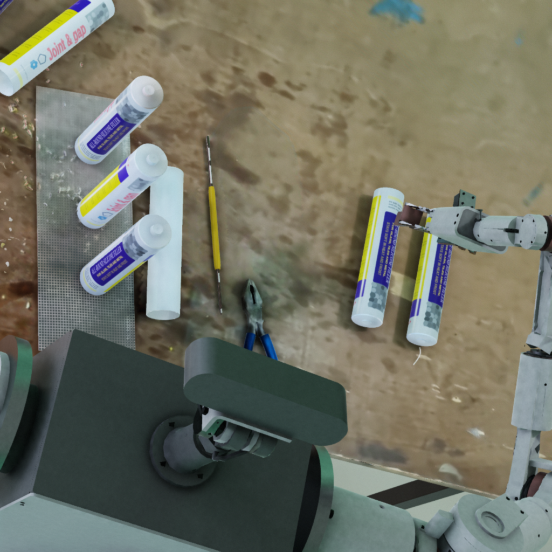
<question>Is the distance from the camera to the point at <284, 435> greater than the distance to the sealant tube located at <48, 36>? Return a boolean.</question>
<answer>false</answer>
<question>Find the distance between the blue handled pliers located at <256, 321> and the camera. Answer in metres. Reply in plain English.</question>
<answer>The blue handled pliers located at <256, 321> sits 2.35 m from the camera.</answer>
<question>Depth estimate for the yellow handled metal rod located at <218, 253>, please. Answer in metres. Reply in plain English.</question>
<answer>Relative to the camera, the yellow handled metal rod located at <218, 253> sits at a depth of 2.35 m.</answer>
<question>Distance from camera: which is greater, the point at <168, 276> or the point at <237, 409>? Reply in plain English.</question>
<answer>Ranking the point at <168, 276> and the point at <237, 409> by depth, the farther comes out as the point at <168, 276>.</answer>
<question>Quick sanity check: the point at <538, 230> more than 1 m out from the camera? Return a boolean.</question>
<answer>true</answer>
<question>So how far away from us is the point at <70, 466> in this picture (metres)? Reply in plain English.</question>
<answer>The point at <70, 466> lies at roughly 1.48 m from the camera.</answer>
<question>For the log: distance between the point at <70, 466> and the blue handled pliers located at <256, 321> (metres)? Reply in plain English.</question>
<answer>The Euclidean distance from the point at <70, 466> to the blue handled pliers located at <256, 321> measures 0.89 m.</answer>
